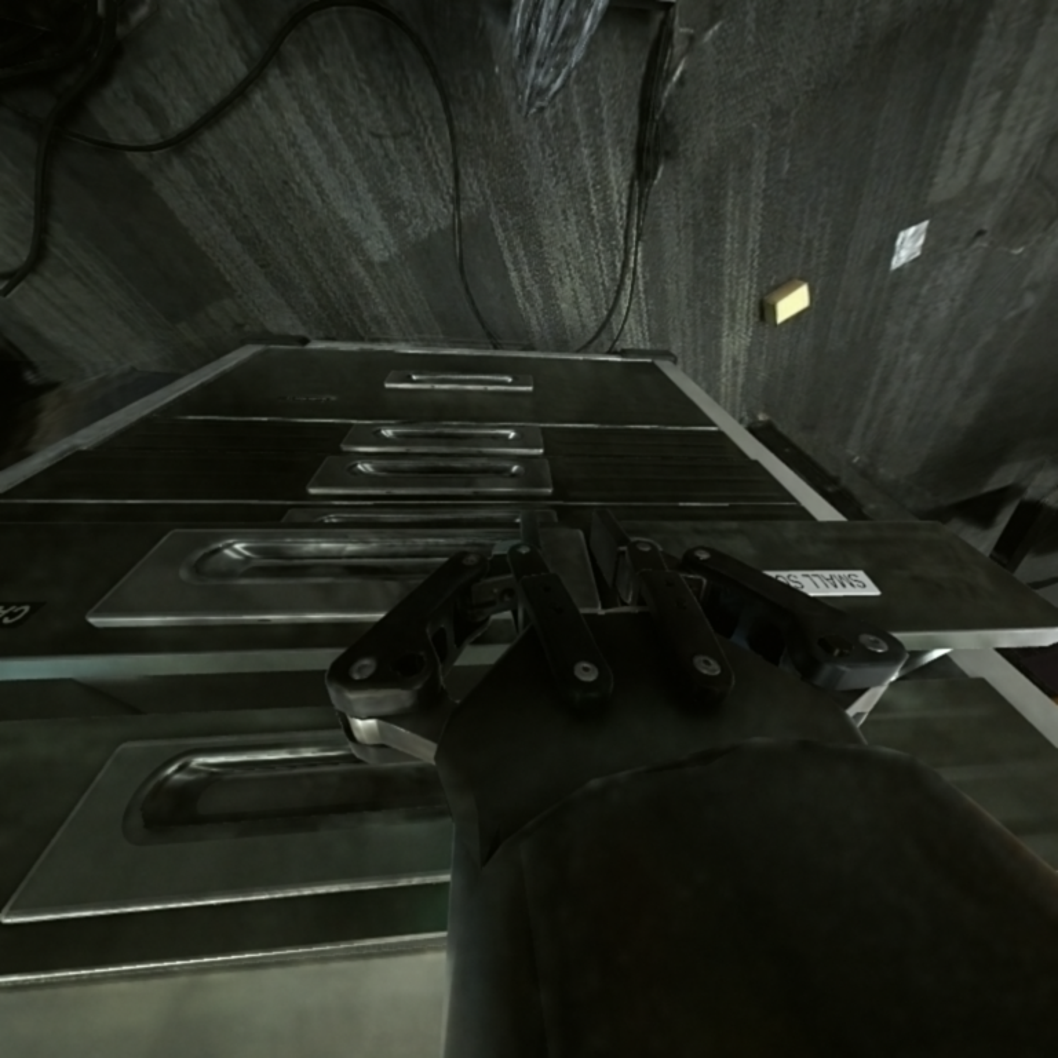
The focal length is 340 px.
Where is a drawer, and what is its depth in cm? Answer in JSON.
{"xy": [583, 400], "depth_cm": 45.1}
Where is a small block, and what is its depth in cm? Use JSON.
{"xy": [795, 295], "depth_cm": 65.9}
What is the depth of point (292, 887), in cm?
11.2
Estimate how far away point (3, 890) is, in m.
0.111
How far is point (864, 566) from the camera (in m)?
0.172
